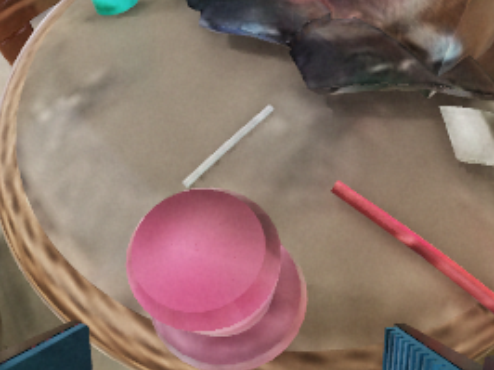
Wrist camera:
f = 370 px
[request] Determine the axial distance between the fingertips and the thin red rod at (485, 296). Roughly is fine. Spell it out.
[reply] Seven centimetres
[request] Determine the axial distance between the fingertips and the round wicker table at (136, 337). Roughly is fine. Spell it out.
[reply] Seven centimetres
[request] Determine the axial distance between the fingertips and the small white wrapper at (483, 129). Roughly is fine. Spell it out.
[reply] Ten centimetres
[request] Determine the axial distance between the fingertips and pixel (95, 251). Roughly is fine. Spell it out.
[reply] Nine centimetres
